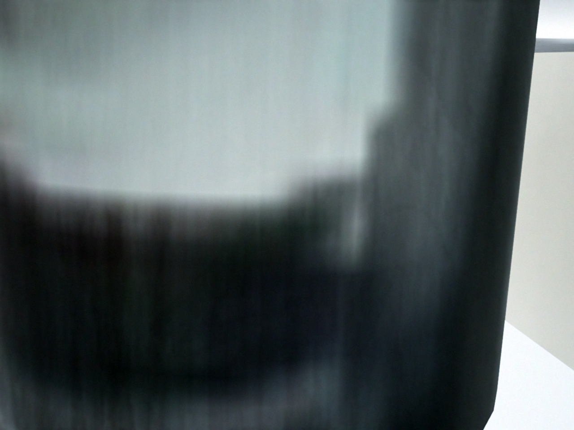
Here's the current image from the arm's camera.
Depth of the surface at column 474, row 27 from the viewer? Roughly is fine. Answer in a sentence.
The camera is 0.07 m from the surface at column 474, row 27.
I'm checking: the surface at column 159, row 257 further than 0.1 m from the camera? (Y/N)
N.
How much distance lies between the surface at column 255, row 378 and the surface at column 521, row 63, point to point? Roughly is fine. Tell me briefly.
About 0.05 m apart.
For this image, determine the depth of the surface at column 321, row 170. Roughly is fine. Answer in a sentence.
The surface at column 321, row 170 sits about 0.07 m away.
Please give distance of the surface at column 381, row 304 from the surface at column 474, row 27. Roughly is fine. Tell me briefly.
Straight line: 0.03 m.
Estimate how far from the lens the surface at column 255, row 378 is. Roughly is fine. Tell me briefly.
0.07 m or so.
